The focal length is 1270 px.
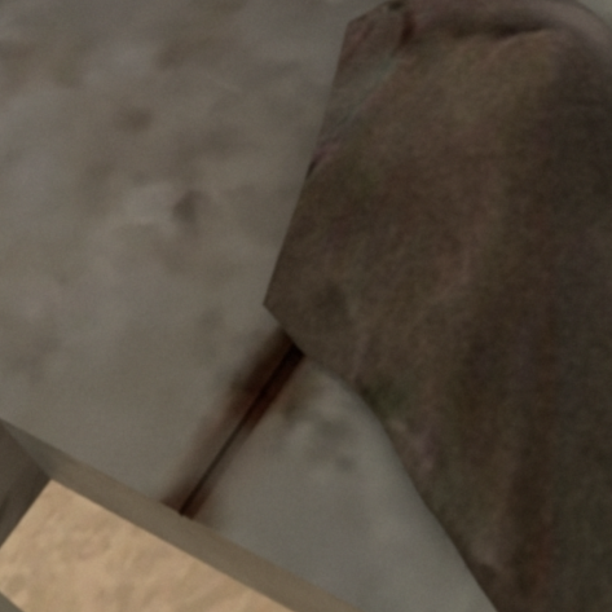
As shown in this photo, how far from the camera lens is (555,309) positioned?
29.3cm

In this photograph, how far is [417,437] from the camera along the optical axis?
0.959ft

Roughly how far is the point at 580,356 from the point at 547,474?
2.9 cm

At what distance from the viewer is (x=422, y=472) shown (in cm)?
28.9

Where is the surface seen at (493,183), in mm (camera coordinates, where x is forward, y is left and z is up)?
(314, -47, 31)

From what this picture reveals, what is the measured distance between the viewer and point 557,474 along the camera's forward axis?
27.7cm

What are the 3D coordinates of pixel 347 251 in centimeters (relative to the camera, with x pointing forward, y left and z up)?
(32.2, -1.1, 1.4)

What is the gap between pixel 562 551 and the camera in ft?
0.887

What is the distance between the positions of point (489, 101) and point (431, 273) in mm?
51

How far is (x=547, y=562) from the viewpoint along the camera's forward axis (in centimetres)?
27.0

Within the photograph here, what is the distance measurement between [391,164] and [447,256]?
0.033 metres

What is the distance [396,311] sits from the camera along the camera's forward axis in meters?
0.309

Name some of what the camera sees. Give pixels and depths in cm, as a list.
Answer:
- dark brown rag (458,242): 31.0 cm

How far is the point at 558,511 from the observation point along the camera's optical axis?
274 mm

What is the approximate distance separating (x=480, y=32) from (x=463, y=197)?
0.187 feet
